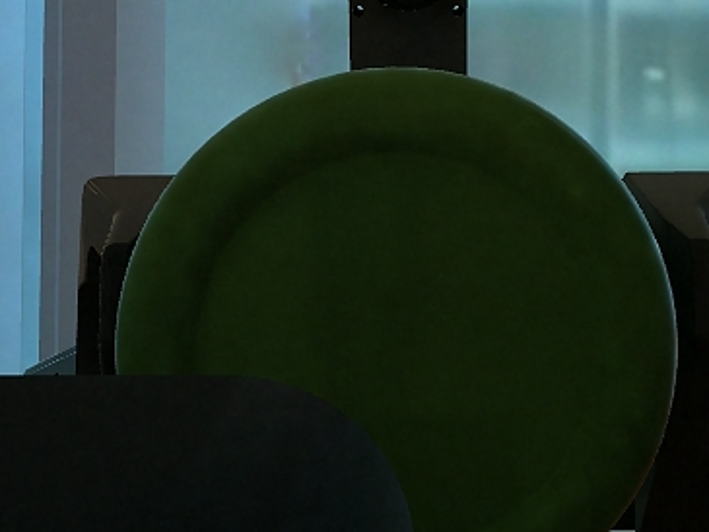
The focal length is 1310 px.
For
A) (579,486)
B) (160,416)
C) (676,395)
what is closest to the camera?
(160,416)

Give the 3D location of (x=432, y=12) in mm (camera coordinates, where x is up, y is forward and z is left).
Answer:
(54, 278, -16)

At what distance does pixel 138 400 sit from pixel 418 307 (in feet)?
0.270

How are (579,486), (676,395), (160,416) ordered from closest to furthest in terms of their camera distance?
(160,416), (579,486), (676,395)

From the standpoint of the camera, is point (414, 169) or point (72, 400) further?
point (414, 169)

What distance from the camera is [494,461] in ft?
0.399

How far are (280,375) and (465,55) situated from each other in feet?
0.555

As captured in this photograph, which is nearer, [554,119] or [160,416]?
[160,416]

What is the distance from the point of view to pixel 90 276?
234 mm

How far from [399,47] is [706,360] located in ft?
0.423

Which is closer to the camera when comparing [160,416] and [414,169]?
[160,416]

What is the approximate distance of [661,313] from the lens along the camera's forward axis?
0.398ft

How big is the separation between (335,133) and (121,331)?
0.027 m

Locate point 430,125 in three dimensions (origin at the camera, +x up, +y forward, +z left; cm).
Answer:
(1.3, 12.1, -0.7)

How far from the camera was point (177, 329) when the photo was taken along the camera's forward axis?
0.123 meters

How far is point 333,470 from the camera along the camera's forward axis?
0.122ft

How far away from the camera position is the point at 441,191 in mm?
122

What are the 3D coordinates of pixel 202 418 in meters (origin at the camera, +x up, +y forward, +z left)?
(-0.004, 0.038, 0.004)

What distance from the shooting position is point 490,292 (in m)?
0.122

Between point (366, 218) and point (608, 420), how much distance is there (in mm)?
29

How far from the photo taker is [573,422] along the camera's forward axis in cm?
12.1

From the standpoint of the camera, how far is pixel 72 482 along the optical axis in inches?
1.30
